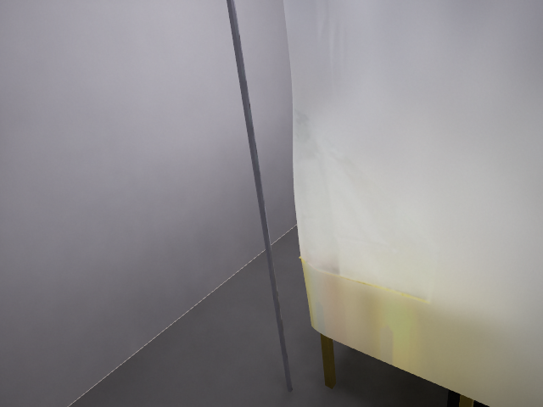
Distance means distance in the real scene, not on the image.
A straight line from point (125,293) to point (177,226) would be 0.47 meters long.
The depth of point (221,348) is 2.15 meters.
For point (125,293) versus point (262,114), the deeper object is point (262,114).
In this image, point (171,104) is behind point (19,148) by roughly 0.54 meters.
The distance between the lens and point (177,226) is 2.28 meters.
The estimated depth of point (301,320) from the camera is 2.26 meters.
